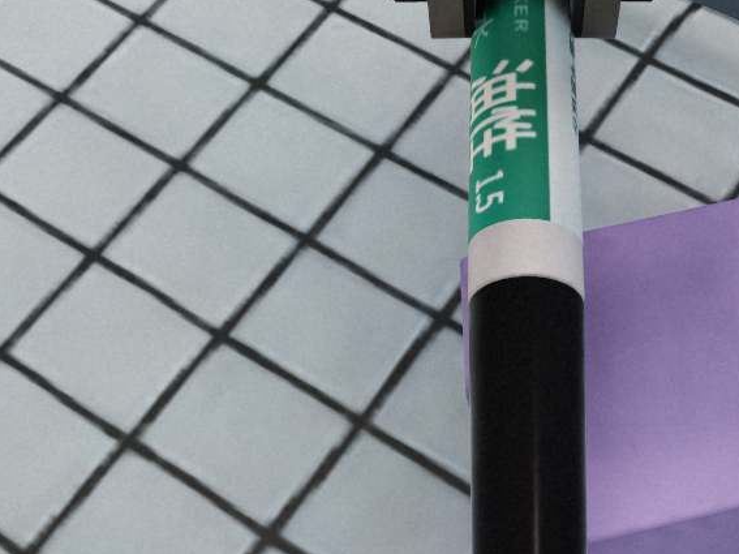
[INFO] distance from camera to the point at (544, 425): 15 cm.
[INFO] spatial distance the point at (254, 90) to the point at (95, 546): 15 cm.
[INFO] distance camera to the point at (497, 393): 15 cm.
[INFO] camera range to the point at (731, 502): 25 cm.
